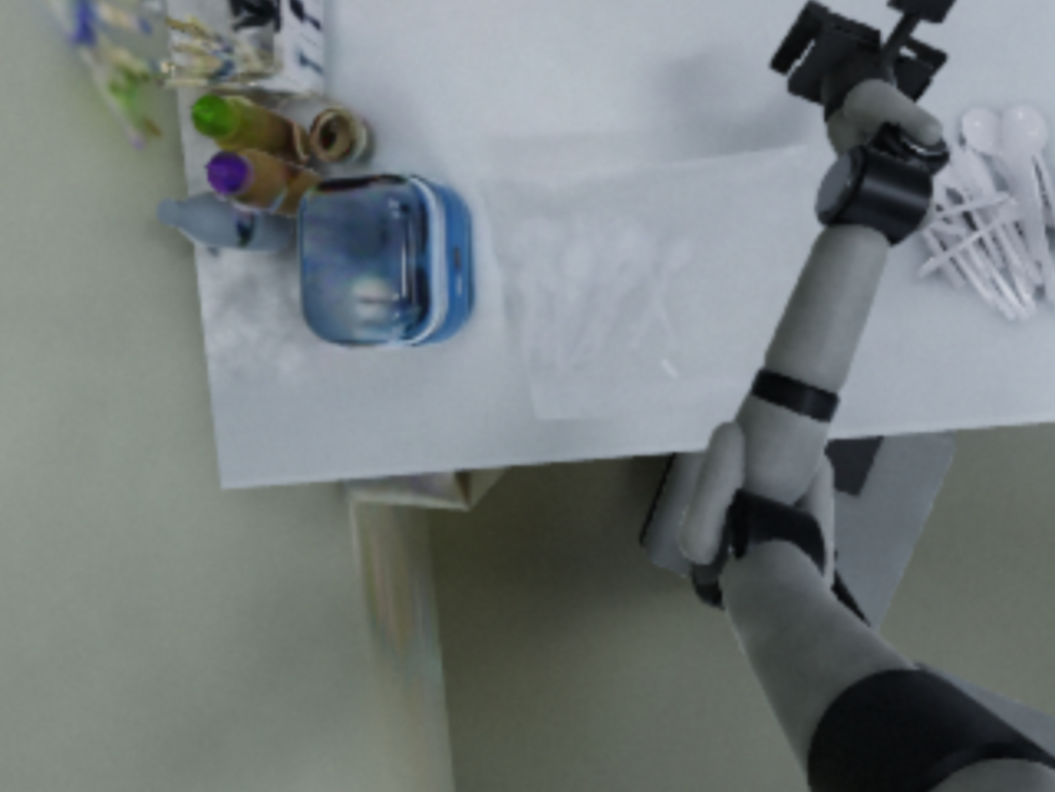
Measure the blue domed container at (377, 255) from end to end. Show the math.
True span ≈ 18.3 cm
Edge pixels: (367, 174), (367, 345)
Span in pixels = 345 - 174 = 171 px
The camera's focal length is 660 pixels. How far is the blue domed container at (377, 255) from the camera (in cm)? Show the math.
Depth = focal length · true span / span in pixels = 660 · 18.3 / 171 = 70.6 cm
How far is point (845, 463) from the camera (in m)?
1.259
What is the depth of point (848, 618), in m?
0.363
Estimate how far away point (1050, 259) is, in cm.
69.6
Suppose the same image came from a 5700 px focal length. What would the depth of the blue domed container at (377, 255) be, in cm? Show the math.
Depth = focal length · true span / span in pixels = 5700 · 18.3 / 171 = 610.0 cm
